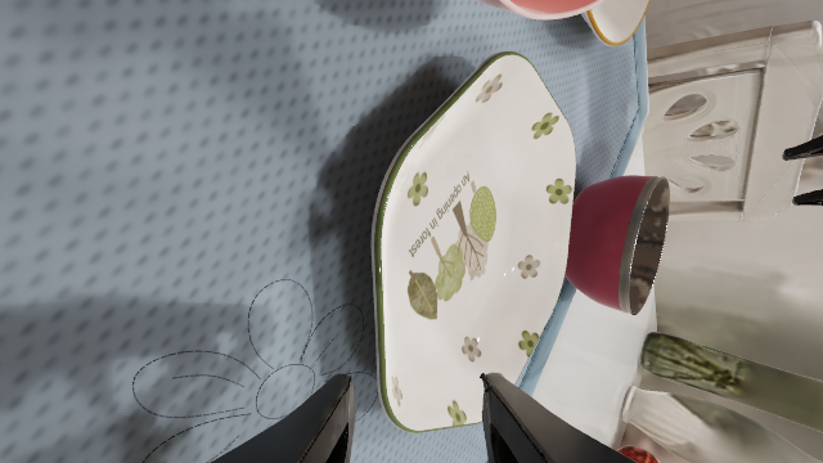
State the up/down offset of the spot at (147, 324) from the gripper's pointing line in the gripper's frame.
up by 1.2 cm
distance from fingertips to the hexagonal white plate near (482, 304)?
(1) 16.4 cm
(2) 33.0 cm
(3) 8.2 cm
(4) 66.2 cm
1
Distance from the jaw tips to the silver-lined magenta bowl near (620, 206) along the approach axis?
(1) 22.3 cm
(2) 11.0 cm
1
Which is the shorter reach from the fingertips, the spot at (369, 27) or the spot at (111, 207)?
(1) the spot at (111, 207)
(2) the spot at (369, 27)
1
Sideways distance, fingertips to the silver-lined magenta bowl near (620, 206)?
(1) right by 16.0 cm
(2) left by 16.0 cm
1
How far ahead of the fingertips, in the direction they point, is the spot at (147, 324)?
1.5 cm
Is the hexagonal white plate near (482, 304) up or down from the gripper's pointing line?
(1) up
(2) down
2
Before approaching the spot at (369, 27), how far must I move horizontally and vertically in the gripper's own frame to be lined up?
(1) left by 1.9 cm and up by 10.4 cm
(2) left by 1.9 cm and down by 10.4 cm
1
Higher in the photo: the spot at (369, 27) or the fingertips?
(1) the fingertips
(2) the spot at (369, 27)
2
